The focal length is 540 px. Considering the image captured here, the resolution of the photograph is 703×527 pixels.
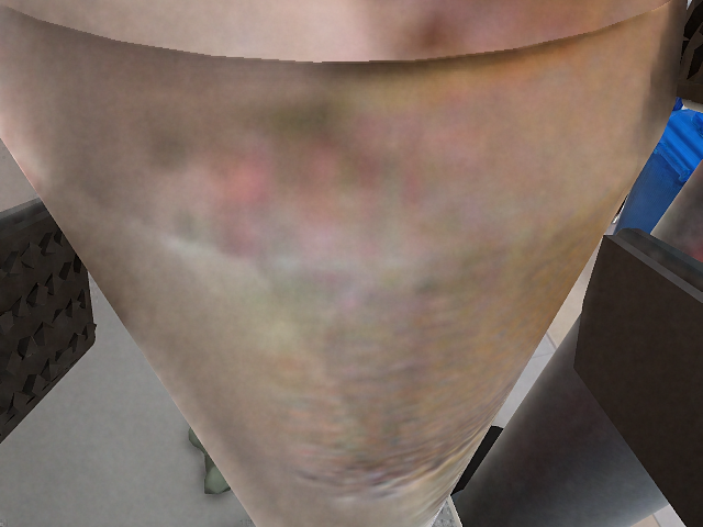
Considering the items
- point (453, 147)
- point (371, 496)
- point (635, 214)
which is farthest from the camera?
point (635, 214)

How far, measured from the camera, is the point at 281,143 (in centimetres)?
3.1

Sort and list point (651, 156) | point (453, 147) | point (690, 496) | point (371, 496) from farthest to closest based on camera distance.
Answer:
point (651, 156)
point (371, 496)
point (690, 496)
point (453, 147)

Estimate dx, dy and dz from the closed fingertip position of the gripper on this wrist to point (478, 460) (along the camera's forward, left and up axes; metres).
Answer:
(1.052, -0.272, -0.415)

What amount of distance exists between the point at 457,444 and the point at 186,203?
57 mm

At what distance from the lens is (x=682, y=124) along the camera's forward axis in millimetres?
1260

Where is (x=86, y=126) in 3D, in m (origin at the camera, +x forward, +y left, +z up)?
(0.034, 0.017, 0.009)

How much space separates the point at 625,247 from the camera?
7.8 cm

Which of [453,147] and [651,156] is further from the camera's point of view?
[651,156]

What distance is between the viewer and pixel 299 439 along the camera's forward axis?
0.203 ft

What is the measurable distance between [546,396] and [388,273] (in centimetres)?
56.1

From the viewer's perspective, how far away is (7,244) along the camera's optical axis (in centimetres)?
6.7

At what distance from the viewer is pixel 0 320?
65 mm

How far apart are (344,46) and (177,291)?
0.079 ft

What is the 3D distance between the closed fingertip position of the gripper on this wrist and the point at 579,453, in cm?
50.3

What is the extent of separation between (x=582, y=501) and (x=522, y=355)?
1.910 feet

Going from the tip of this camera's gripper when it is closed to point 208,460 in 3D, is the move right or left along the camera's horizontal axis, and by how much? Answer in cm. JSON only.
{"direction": "left", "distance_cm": 8.3}

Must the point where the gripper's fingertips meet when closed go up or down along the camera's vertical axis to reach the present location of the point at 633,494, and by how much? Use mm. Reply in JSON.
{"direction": "down", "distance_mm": 211}

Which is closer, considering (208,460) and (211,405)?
(211,405)

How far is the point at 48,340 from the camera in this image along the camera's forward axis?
0.255ft

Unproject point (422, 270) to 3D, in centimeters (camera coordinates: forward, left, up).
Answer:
(3.7, -0.5, 0.0)

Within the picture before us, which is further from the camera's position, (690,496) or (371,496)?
(371,496)

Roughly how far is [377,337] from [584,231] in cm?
1.9

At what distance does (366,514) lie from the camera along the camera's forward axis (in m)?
0.089

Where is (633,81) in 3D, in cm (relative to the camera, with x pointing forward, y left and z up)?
(3.7, -1.9, 1.2)

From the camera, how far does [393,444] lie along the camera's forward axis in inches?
2.53

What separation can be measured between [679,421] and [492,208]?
4.6cm
